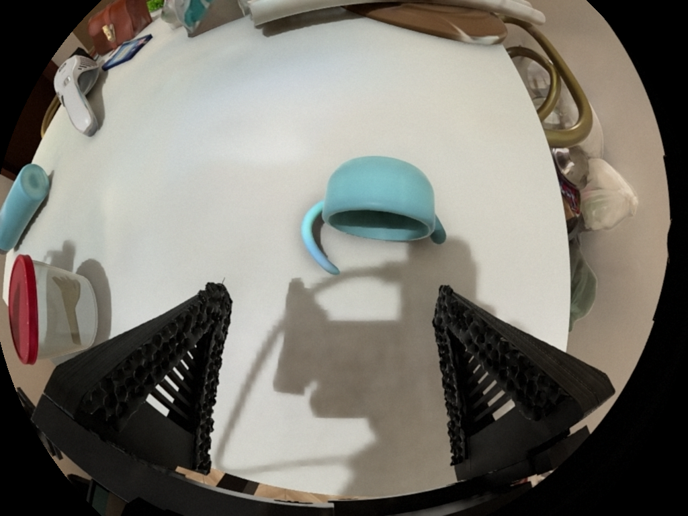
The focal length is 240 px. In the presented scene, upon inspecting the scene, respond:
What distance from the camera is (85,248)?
0.161 m

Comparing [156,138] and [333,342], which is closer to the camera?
[333,342]

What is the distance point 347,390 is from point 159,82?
16.32 inches

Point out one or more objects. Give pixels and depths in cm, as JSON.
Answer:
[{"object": "round brown tray", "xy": [461, 21], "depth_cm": 19.9}]

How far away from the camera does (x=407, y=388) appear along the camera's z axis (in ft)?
0.487

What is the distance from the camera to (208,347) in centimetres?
7.9

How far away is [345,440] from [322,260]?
0.429 feet

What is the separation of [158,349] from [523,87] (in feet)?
1.360

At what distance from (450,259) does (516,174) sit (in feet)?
0.381

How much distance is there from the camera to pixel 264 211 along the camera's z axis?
0.552 ft

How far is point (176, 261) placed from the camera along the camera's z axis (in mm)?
161

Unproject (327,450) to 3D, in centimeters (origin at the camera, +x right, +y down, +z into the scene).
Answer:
(-1.2, 14.0, 13.9)

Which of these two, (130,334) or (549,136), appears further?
(549,136)

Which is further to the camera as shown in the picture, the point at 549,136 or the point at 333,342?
the point at 549,136

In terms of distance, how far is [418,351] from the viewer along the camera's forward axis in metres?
0.153

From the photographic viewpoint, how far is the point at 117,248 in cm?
16.2

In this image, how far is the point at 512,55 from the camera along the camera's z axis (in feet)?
1.019

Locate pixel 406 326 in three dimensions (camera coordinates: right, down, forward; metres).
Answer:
(0.042, 0.046, 0.156)
